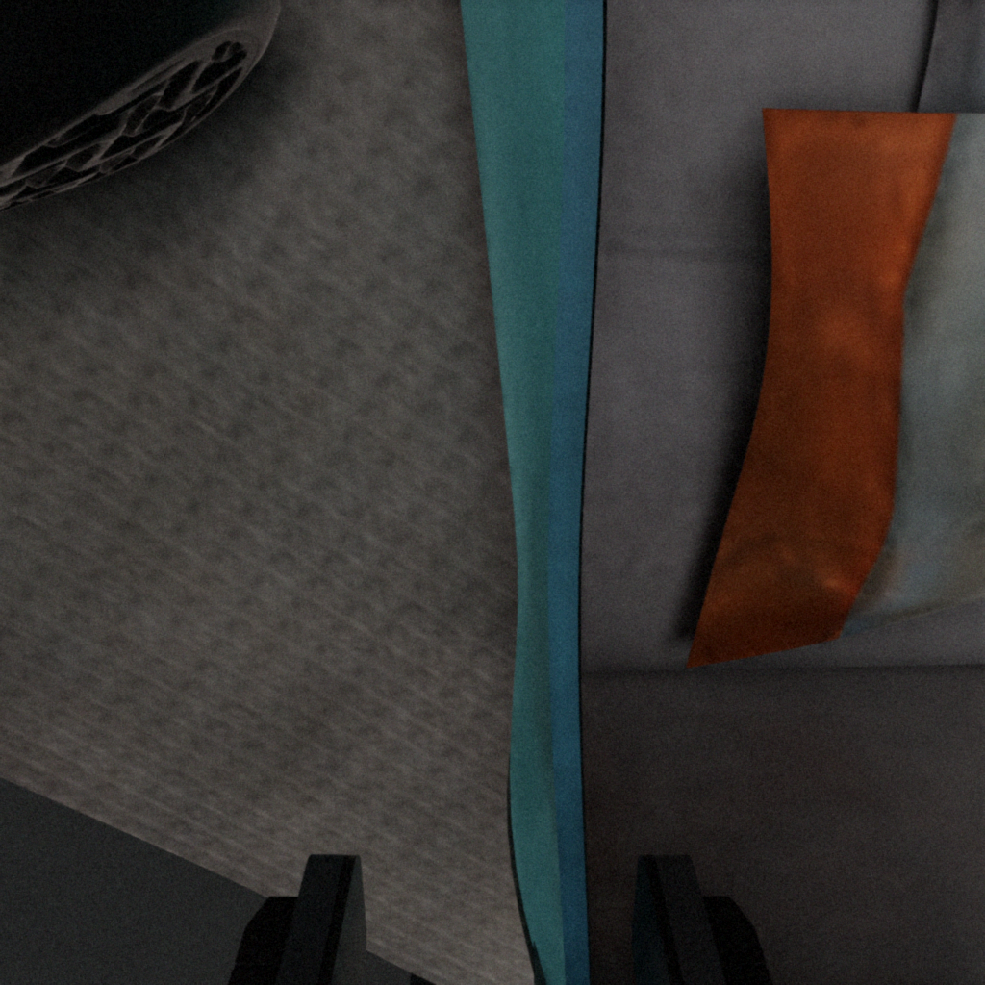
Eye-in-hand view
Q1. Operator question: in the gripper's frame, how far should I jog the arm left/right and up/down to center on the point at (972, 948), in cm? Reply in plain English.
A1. To line the gripper up with the point at (972, 948) in its own frame, it should move 8.1 cm right and 2.6 cm down.

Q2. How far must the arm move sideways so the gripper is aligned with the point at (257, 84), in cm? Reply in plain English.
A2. With respect to the gripper tips, the lateral displacement of the point at (257, 84) is 4.6 cm left.

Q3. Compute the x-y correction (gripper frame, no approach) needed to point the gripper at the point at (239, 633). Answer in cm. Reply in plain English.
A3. To center the point at (239, 633) on the tool axis, the gripper moves 6.4 cm left and 1.8 cm down.

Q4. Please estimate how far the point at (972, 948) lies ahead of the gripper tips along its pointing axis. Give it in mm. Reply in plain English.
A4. The fingertips would draw even with the point at (972, 948) after a forward move of 18 mm.

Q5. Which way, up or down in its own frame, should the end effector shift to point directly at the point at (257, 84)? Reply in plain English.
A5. In the gripper's own frame, pointing straight at the point at (257, 84) requires the gripper to move up.

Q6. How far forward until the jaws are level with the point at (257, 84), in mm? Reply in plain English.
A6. Along where the gripper points, the separation between its tips and the point at (257, 84) is 102 mm.

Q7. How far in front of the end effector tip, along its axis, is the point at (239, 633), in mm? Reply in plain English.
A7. In the gripper's forward direction, the gap from the tips to the point at (239, 633) measures 103 mm.

